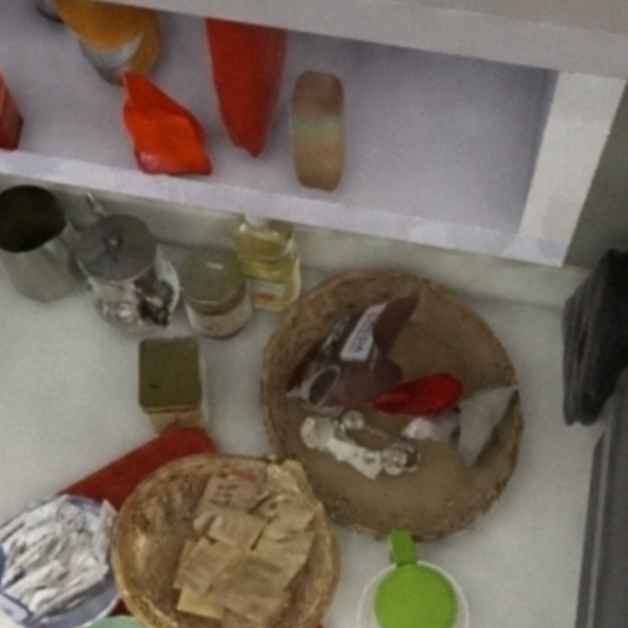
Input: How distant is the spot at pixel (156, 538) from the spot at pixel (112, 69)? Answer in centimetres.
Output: 54.7 centimetres.
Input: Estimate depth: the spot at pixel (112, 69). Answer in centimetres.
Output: 88.6 centimetres.
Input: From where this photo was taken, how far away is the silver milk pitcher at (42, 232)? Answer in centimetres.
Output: 142.8 centimetres.
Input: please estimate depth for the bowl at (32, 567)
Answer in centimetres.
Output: 118.3 centimetres.
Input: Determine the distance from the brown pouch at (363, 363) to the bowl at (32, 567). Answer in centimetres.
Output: 41.7 centimetres.
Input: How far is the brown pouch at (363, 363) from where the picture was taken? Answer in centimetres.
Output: 120.5 centimetres.
